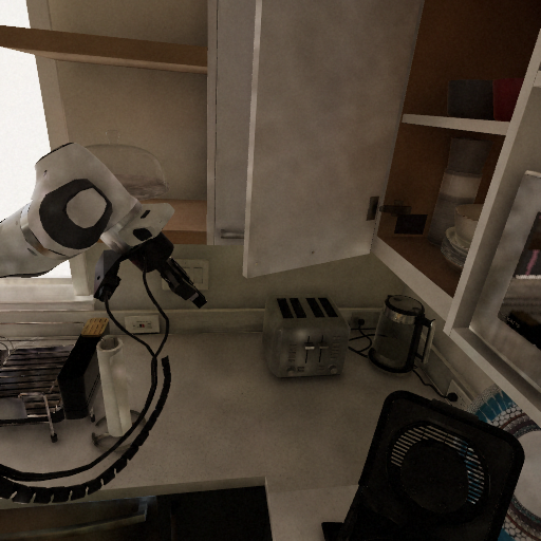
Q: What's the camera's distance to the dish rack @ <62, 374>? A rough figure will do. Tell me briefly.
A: About 95 cm from the camera.
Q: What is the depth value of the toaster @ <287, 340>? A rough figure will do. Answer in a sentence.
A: It's about 119 cm away.
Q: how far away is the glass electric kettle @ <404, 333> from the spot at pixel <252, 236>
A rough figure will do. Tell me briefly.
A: Somewhere around 74 cm.
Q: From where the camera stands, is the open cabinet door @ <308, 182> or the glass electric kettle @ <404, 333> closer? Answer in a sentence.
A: It's the open cabinet door.
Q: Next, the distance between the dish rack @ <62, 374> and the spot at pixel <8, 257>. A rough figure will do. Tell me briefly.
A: Estimated: 54 cm.
